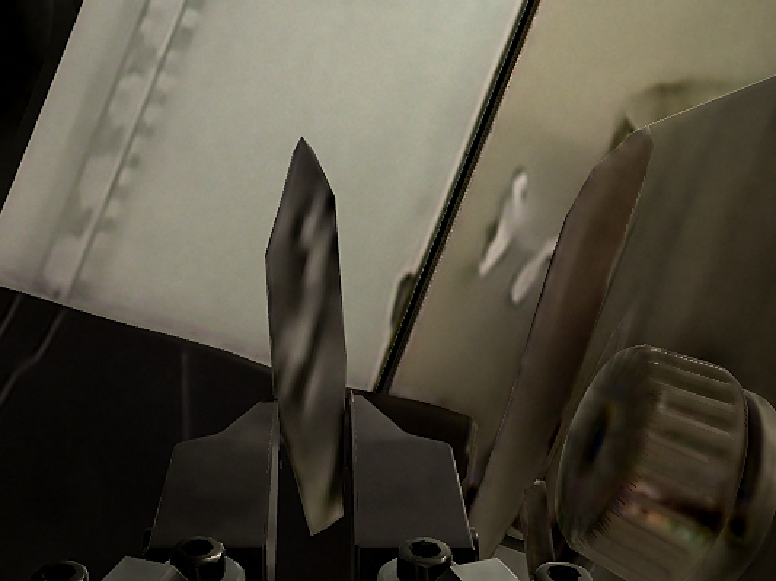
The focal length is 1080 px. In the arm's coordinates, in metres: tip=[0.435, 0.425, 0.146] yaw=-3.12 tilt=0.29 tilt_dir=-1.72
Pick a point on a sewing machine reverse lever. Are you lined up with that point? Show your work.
Sewing machine reverse lever: pixel (497, 504)
Spot straight below the gripper: (287, 350)
Offset right in the picture ≈ 0.044 m
Offset up in the picture ≈ -0.029 m
Picture right, in the arm's axes = (cos(yaw), sin(yaw)) = (cos(-3.12), sin(-3.12)) = (-1.000, -0.022)
Picture up, in the arm's axes = (-sin(yaw), cos(yaw)) = (0.022, -1.000)
Move = offset right · picture right + offset up · picture up = 0.044 · (-1.000, -0.022) + (-0.029) · (0.022, -1.000) = (-0.045, 0.028) m
New position = tip + move = (0.435, 0.425) + (-0.045, 0.028) = (0.390, 0.453) m
Length of the move = √((-0.045)² + 0.028²) = 0.053 m
Lined up (within 0.02 m)? 0.053 ≥ 0.02, so no
